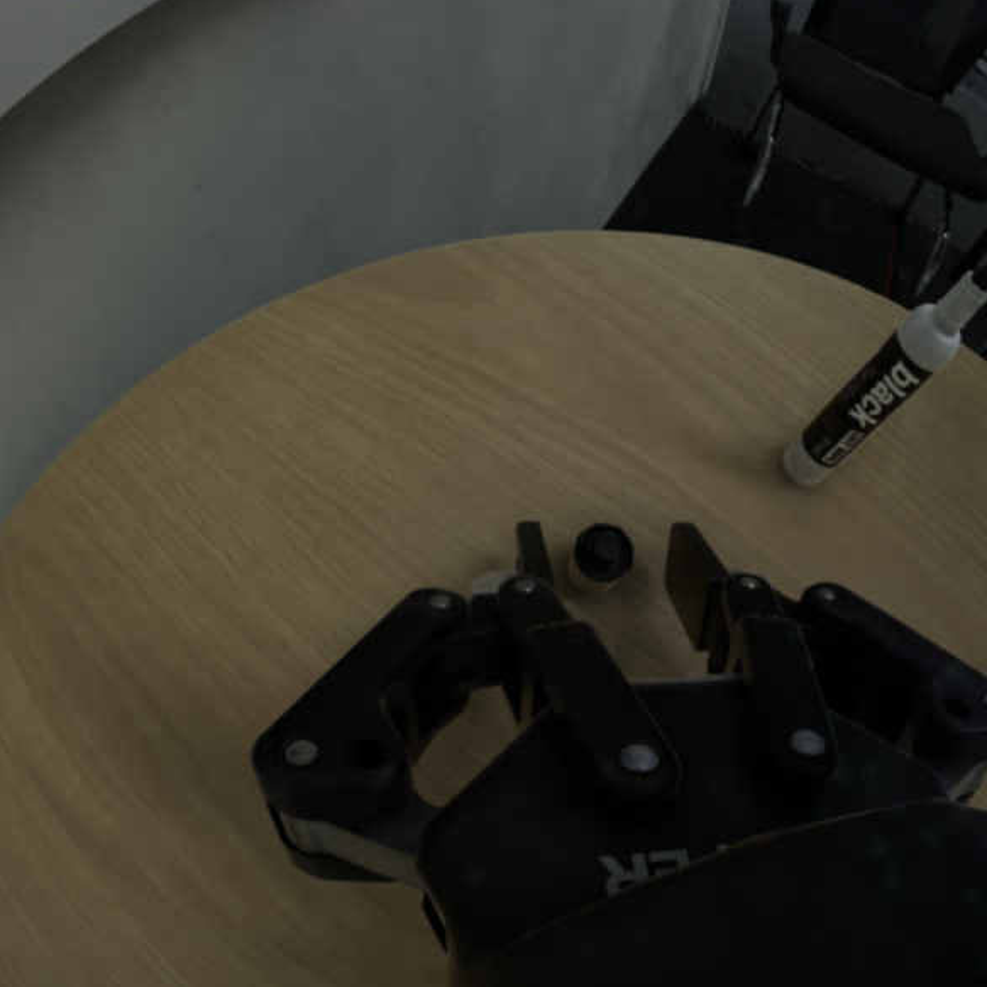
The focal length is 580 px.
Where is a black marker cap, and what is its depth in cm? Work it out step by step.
Pixel: (588, 562)
Opposite edges: (577, 536), (619, 578)
Apparent span = √((619 - 577)² + (578 - 536)²) = 59 px
True span ≈ 1.8 cm
Depth = focal length · true span / apparent span = 580 · 1.8 / 59 = 17.7 cm
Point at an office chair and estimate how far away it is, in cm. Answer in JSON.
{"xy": [891, 92], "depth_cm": 78.6}
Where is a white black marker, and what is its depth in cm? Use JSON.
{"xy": [915, 366], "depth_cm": 12.2}
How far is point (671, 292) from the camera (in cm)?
22.8
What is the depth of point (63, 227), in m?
0.190
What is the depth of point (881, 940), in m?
0.026
